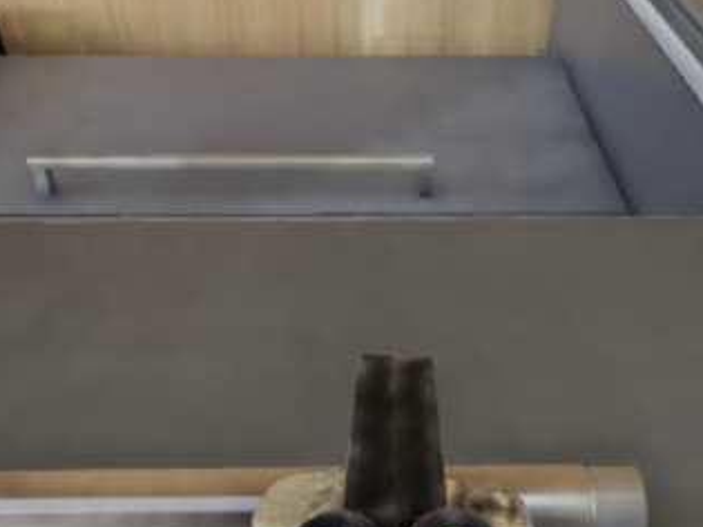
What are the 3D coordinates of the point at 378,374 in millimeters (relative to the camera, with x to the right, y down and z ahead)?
(5, 18, 129)

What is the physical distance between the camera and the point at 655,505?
0.166 meters

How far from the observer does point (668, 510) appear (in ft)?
0.541

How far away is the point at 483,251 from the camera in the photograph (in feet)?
0.773

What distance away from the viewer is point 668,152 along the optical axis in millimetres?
551

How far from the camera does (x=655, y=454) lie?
0.577 feet

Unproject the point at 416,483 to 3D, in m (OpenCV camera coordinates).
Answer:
(0.009, 0.029, 0.107)

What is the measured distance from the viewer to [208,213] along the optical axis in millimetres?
639

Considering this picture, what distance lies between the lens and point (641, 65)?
0.601m

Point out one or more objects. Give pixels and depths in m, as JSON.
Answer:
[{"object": "counter drawer", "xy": [208, 126], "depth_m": 0.752}]

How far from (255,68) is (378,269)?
2.200 ft

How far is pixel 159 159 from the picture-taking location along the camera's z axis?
634 millimetres
